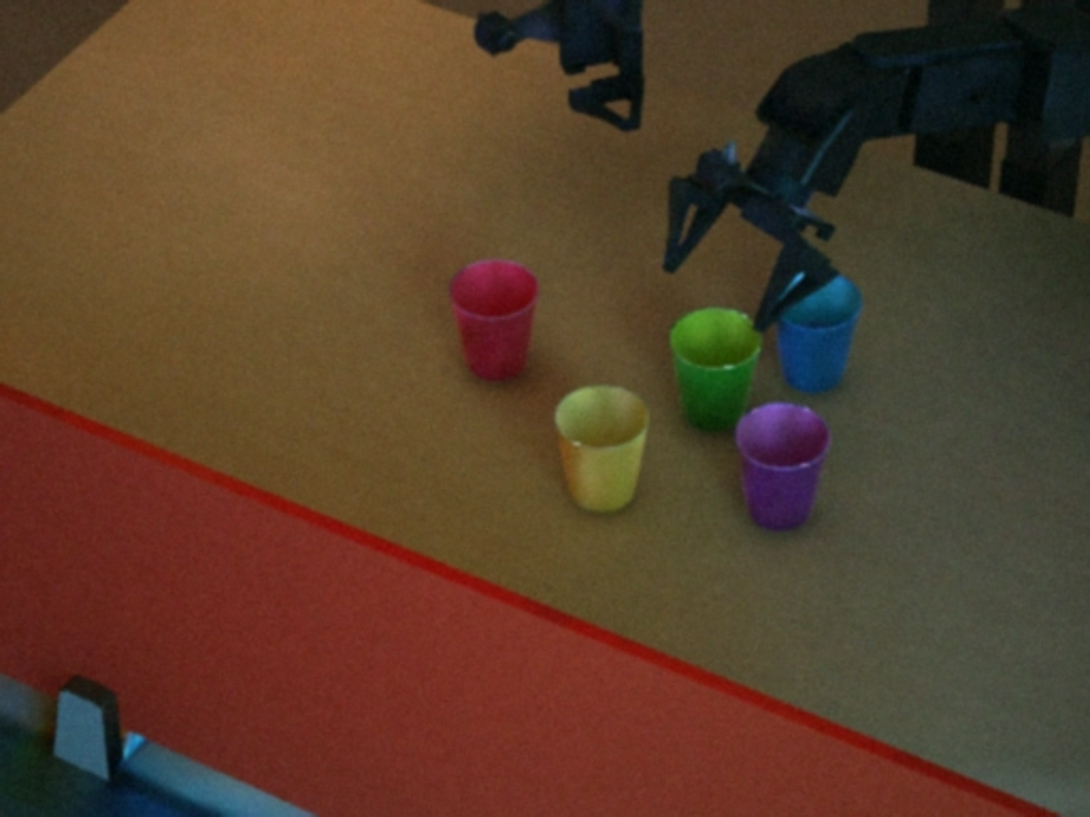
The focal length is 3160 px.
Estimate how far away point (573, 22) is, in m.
2.676
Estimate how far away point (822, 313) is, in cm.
269.0
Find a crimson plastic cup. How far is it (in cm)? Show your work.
Location: (492, 294)
Edge pixels: (493, 259), (493, 380)
Size in the image = 380 - 259 = 121 px
Actual size: about 10.3 cm
Distance = focal length * actual size / size in the image = 3160 * 10.3 / 121 = 269.0 cm
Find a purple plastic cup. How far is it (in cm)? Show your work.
Location: (780, 488)
Edge pixels: (782, 404), (782, 531)
Size in the image = 531 - 404 = 127 px
Actual size: about 10.3 cm
Distance = focal length * actual size / size in the image = 3160 * 10.3 / 127 = 256.3 cm
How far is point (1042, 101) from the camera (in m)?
2.586
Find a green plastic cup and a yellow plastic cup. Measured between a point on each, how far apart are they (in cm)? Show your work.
Green plastic cup: pixel (722, 364), depth: about 266.5 cm
Yellow plastic cup: pixel (612, 441), depth: about 259.7 cm
Offset across the image: about 11.4 cm
Depth offset = 266.5 - 259.7 = 6.8 cm
Total distance = sqrt(offset across the image^2 + depth offset^2) = sqrt(11.4^2 + 6.8^2) = 13.3 cm
